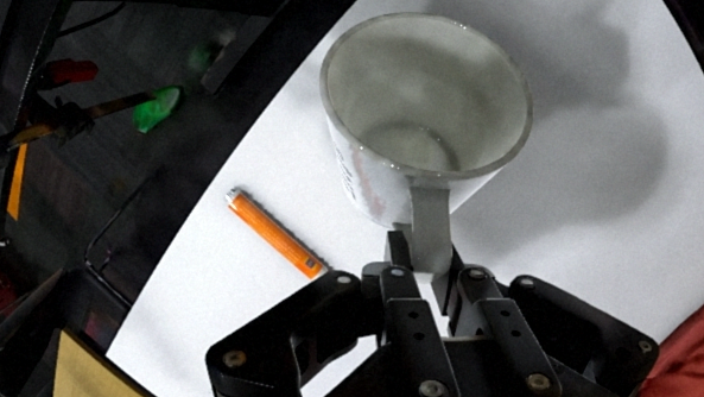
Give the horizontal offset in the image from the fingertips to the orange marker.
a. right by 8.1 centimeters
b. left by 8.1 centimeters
b.
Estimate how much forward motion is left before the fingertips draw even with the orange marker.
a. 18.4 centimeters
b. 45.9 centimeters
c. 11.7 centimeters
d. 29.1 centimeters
c.
